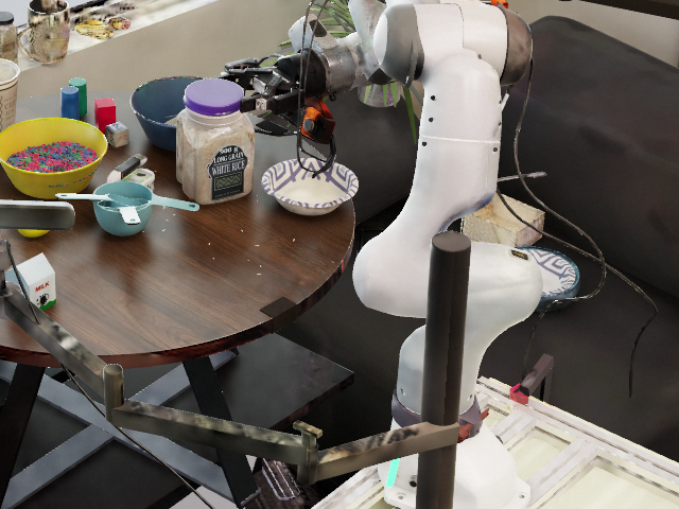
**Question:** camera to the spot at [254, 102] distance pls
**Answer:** 311 cm

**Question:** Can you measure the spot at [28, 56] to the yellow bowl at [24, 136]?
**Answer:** 75 cm

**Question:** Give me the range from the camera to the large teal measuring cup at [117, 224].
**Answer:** 303 cm

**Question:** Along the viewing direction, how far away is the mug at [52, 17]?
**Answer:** 388 cm

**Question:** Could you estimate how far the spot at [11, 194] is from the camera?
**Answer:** 315 cm

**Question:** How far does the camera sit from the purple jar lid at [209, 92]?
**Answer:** 310 cm

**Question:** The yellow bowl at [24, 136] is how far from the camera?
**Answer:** 321 cm

